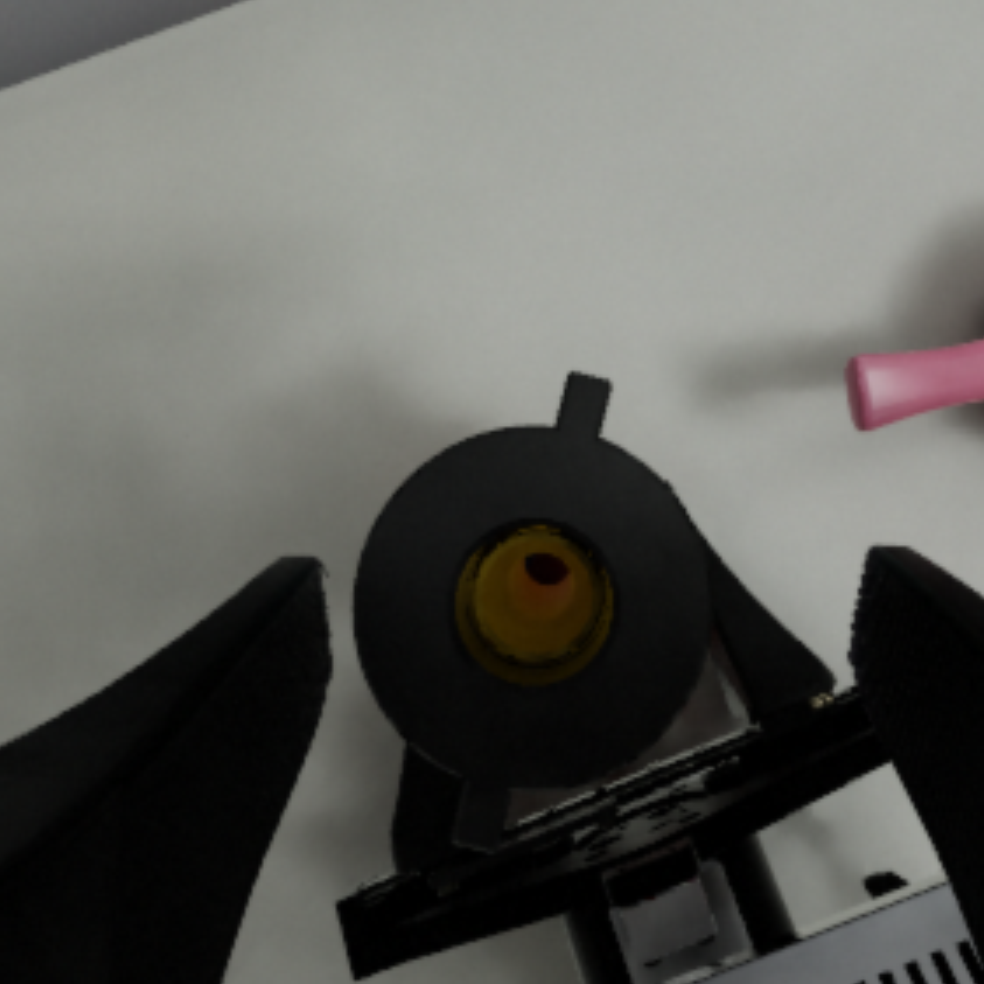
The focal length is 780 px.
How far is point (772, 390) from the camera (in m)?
0.270
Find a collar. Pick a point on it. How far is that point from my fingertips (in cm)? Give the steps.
Where the fingertips would meet: at (596, 599), depth: about 12.1 cm
Collar: at (432, 513), depth: about 14.6 cm
Forward = object depth - fingertip depth = 14.6 - 12.1 = 2.5 cm
Right of the fingertips: about -3.1 cm
Down from the fingertips: about -1.0 cm
Total distance = sqrt(forward^2 + right^2 + down^2) = sqrt(2.5^2 + (-3.1)^2 + (-1.0)^2) = 4.1 cm
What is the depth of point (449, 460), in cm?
14.7
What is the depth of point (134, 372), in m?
0.265
